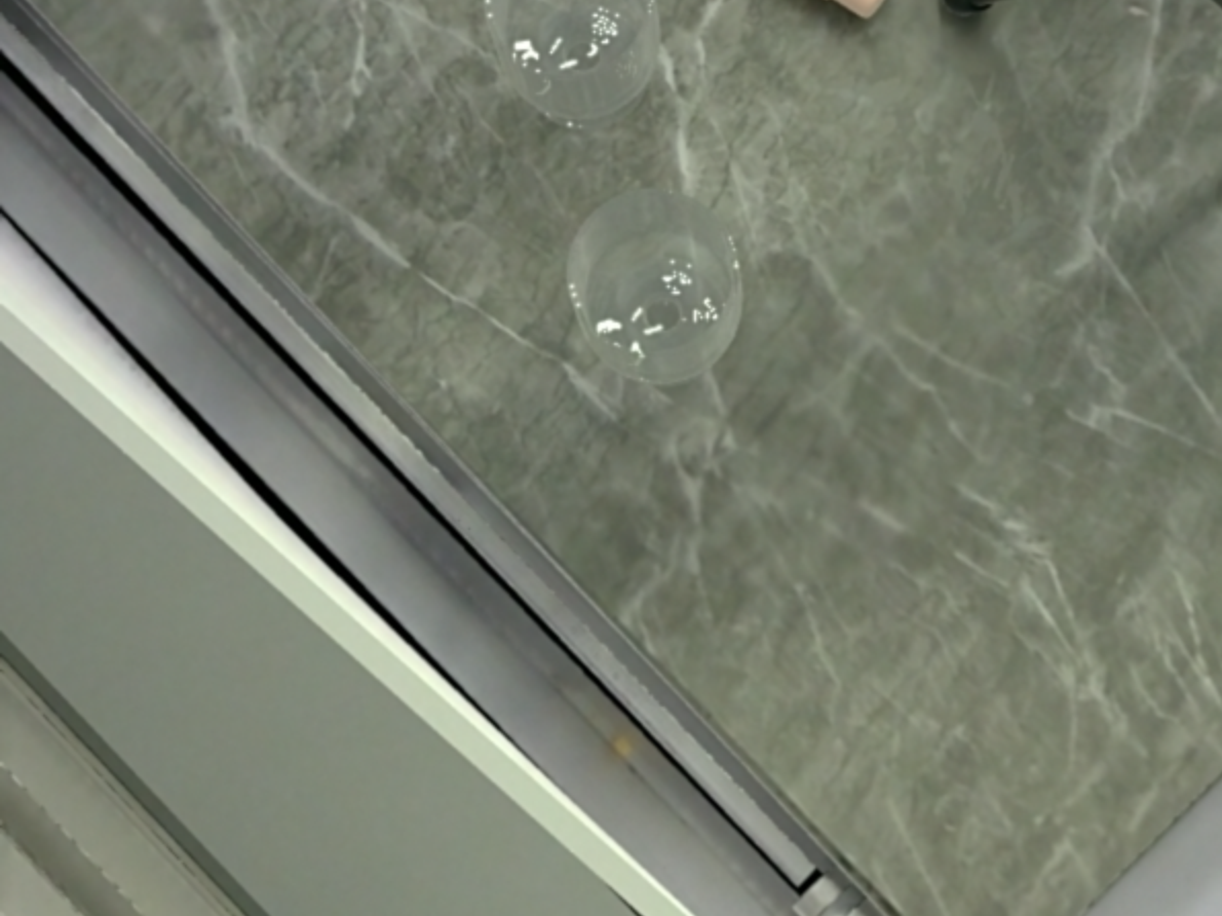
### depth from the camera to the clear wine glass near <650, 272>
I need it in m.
1.46 m

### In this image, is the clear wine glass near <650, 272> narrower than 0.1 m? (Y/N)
Y

